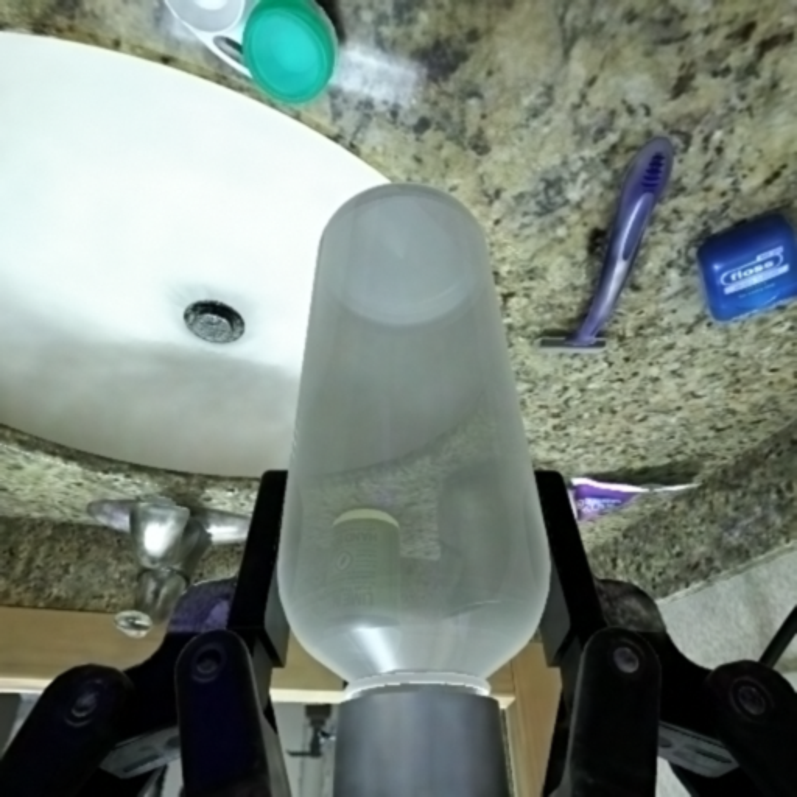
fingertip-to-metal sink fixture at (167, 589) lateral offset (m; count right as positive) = -0.201
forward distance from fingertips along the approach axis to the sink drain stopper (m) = 0.340
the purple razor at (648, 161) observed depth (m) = 0.221
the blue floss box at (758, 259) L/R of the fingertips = right
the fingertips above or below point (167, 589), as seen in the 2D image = above
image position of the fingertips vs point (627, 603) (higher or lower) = higher
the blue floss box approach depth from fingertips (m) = 0.143
